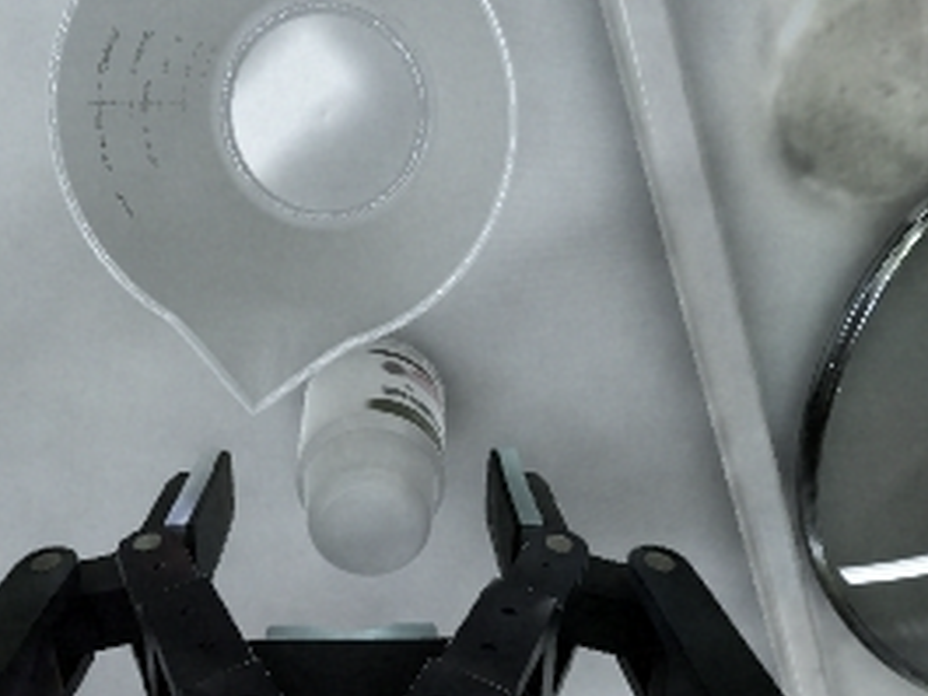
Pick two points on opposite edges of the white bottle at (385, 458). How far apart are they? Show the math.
True size ≈ 3.8 cm
Edges: (298, 458), (444, 458)
Size in pixels = 444 − 298 = 146 px
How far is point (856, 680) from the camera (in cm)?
25.8
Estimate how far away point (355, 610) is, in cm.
25.7
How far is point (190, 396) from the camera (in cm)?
23.0
